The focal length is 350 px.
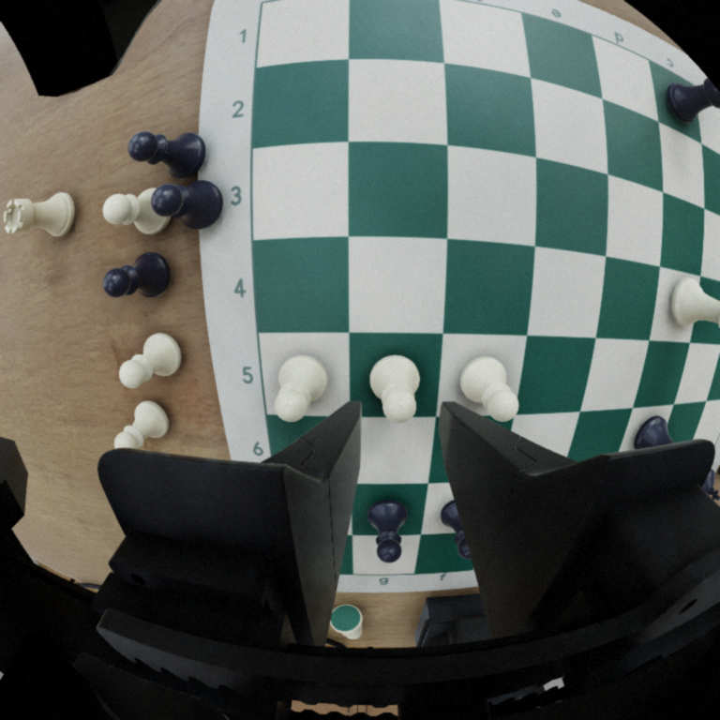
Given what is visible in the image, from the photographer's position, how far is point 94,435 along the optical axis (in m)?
0.17

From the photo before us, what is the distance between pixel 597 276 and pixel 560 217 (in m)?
0.03

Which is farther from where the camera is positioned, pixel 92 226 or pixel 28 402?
pixel 28 402

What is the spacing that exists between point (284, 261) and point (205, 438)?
9.8cm

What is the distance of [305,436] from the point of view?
0.254ft

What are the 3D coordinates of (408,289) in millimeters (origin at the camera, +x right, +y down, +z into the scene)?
(19, -28, 136)

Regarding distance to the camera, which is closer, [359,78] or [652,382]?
[359,78]

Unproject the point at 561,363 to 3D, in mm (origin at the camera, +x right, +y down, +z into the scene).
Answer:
(93, 2, 145)

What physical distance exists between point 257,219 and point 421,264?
6.7 centimetres

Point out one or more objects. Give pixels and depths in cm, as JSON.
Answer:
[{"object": "dark blue pawn", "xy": [390, 513], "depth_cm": 16.2}, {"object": "white pawn", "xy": [398, 376], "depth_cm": 13.4}, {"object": "white chessman", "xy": [36, 217], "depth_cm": 10.4}]

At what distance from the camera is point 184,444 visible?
0.548 feet

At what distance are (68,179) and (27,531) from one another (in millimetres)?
350

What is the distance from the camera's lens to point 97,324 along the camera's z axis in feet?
0.48

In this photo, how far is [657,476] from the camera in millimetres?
37

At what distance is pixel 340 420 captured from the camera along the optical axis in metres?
0.09

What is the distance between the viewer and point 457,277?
134 millimetres

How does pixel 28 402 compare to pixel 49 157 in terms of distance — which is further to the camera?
pixel 28 402

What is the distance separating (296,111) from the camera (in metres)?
0.11
